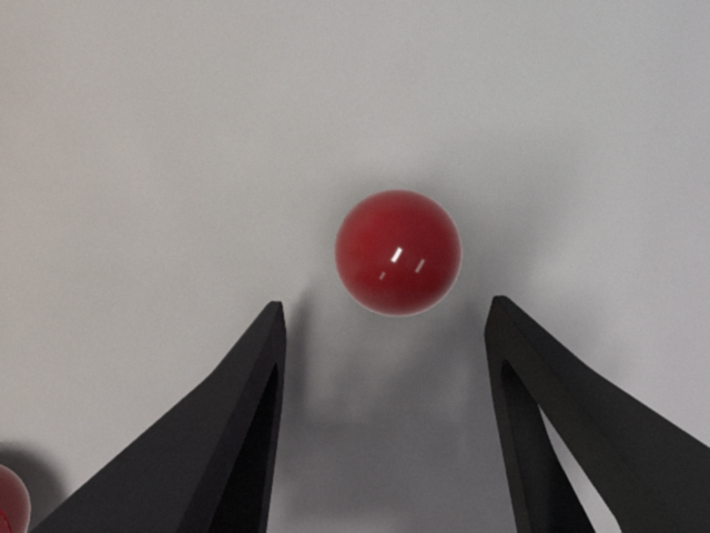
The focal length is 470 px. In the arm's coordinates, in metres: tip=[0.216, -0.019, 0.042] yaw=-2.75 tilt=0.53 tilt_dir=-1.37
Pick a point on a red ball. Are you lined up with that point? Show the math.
Red ball: at (377, 264)
Where the gripper would land: (381, 310)
Gap right in the picture ≈ -0.002 m
Gap up in the picture ≈ 0.014 m
Picture right, in the arm's axes = (cos(yaw), sin(yaw)) = (cos(-2.75), sin(-2.75)) = (-0.924, -0.382)
Picture up, in the arm's axes = (-sin(yaw), cos(yaw)) = (0.382, -0.924)
Move = gap right * picture right + gap up * picture up = -0.002 * (-0.924, -0.382) + 0.014 * (0.382, -0.924) = (0.007, -0.012) m
Target = tip + move = (0.216, -0.019) + (0.007, -0.012) = (0.223, -0.031) m
Distance to move = sqrt(0.007^2 + (-0.012)^2) = 0.014 m
Lined up (within 0.02 m)? 0.014 < 0.02, so yes
